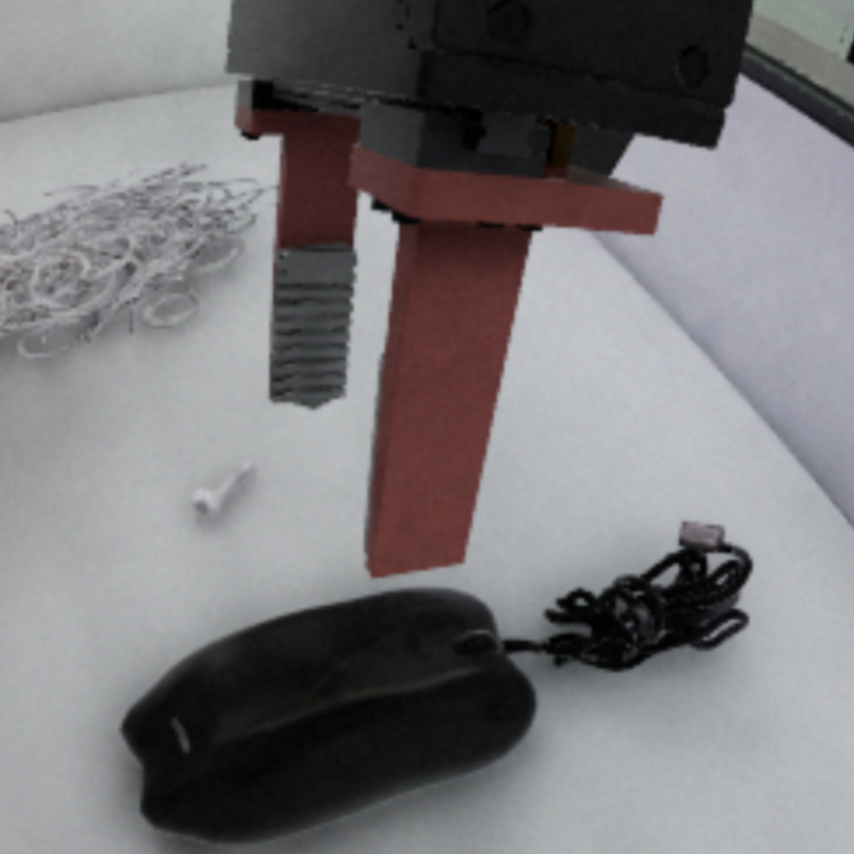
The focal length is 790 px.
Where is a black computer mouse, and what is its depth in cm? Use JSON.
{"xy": [264, 708], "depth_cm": 18.3}
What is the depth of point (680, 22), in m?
0.082
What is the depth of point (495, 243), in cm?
11.5
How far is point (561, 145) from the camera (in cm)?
9.4
